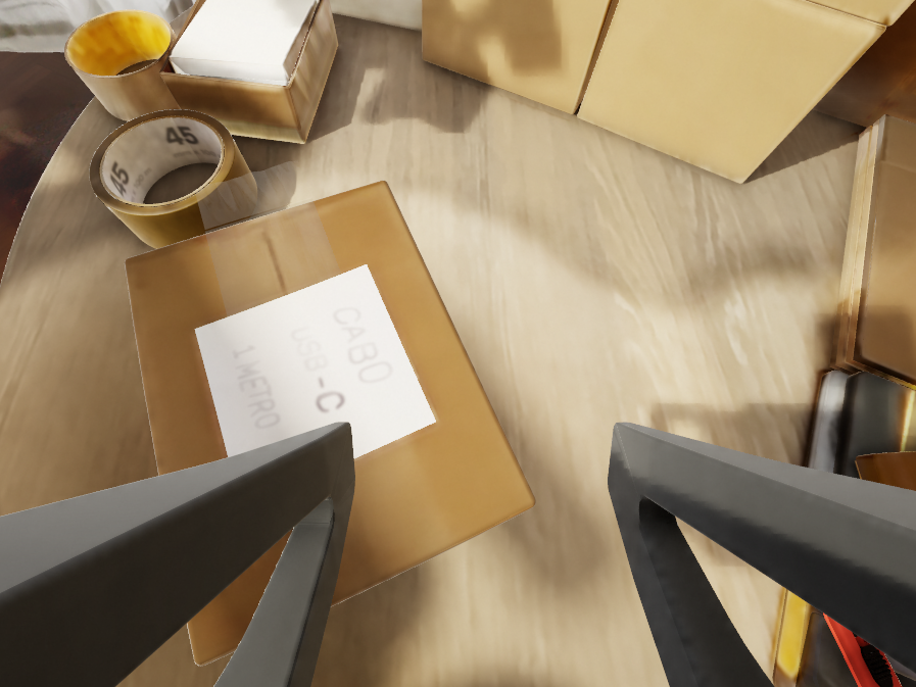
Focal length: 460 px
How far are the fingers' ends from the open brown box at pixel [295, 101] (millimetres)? 345 millimetres
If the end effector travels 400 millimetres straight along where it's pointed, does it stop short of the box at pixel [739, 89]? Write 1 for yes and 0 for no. 0
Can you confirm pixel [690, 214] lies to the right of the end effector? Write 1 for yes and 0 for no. 1
